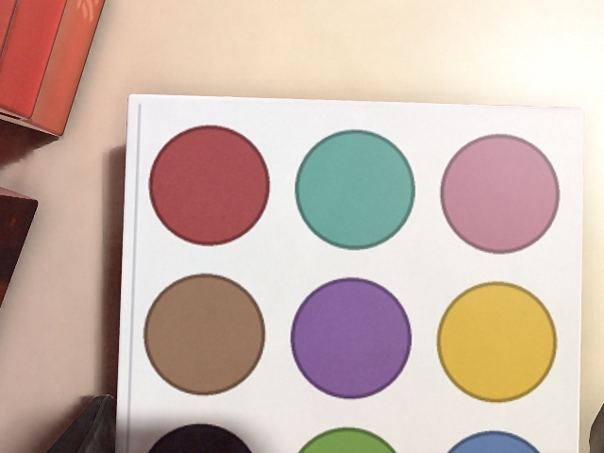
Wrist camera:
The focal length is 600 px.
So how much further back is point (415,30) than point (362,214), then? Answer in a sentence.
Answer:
Point (415,30) is farther by 1.2 inches.
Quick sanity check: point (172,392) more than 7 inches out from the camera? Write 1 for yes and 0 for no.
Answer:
0
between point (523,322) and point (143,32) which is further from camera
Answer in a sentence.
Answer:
The more distant is point (143,32).
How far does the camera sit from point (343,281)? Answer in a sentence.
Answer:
The depth is 4.4 inches.
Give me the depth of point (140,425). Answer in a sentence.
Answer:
Point (140,425) sits about 4.4 inches away.
